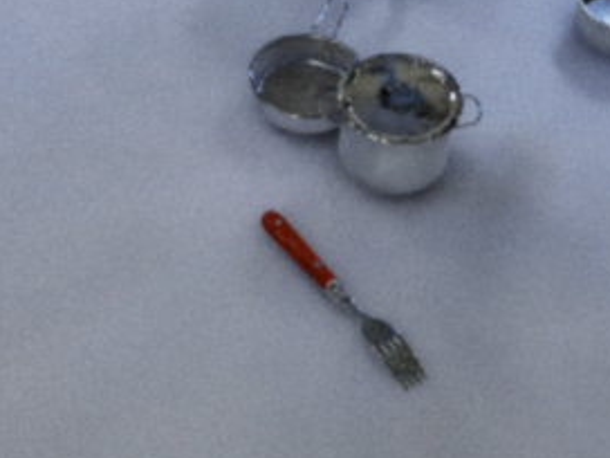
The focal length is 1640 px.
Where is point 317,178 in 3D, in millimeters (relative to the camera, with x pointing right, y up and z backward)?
(10, 41, -1346)

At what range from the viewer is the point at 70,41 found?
1429mm

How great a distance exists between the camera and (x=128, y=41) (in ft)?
4.701

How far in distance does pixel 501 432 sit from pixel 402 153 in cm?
24.1

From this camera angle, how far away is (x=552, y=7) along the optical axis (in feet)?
4.881

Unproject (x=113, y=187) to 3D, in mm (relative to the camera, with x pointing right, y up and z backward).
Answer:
(-153, 33, -1329)

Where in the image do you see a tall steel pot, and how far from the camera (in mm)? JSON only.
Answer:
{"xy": [395, 178], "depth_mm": 1319}

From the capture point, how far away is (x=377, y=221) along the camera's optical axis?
4.332 ft

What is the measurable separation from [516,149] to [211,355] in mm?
331

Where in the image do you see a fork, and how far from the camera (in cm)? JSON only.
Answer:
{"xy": [373, 331], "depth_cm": 123.7}

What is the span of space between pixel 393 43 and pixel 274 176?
0.619 feet

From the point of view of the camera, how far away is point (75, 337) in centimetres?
123.6

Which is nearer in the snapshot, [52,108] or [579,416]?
[579,416]

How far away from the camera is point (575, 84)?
1428mm

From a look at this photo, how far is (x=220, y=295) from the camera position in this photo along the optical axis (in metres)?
1.267

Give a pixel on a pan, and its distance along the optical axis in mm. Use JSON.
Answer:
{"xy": [290, 81], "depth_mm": 1411}

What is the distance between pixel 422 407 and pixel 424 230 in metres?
0.170

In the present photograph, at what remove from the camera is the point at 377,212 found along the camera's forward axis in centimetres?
132.6
